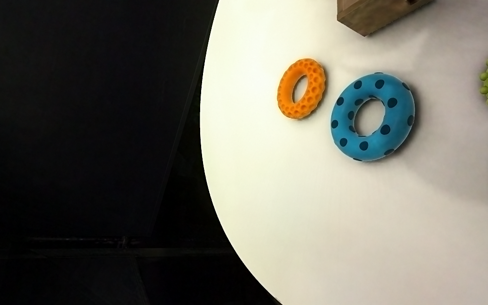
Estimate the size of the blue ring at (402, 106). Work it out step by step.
Real size ≈ 9.3 cm
Edges: (347, 155), (397, 78)
Size in the image = √((397 − 347)² + (155 − 78)²) = 92 px
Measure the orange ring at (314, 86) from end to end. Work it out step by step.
Real size ≈ 8.6 cm
Edges: (291, 118), (311, 58)
Size in the image = √((311 − 291)² + (118 − 58)²) = 63 px
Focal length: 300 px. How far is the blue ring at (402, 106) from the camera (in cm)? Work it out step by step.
Depth = focal length × real size / size in the image = 300 × 9.3 / 92 = 30.3 cm
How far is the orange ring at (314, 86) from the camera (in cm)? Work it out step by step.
Depth = focal length × real size / size in the image = 300 × 8.6 / 63 = 41.0 cm
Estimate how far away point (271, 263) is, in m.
0.45
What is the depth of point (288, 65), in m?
0.50
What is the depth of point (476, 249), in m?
0.25
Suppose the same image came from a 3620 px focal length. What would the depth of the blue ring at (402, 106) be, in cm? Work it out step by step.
Depth = focal length × real size / size in the image = 3620 × 9.3 / 92 = 365.9 cm
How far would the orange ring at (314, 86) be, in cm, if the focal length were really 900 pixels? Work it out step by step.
Depth = focal length × real size / size in the image = 900 × 8.6 / 63 = 122.9 cm
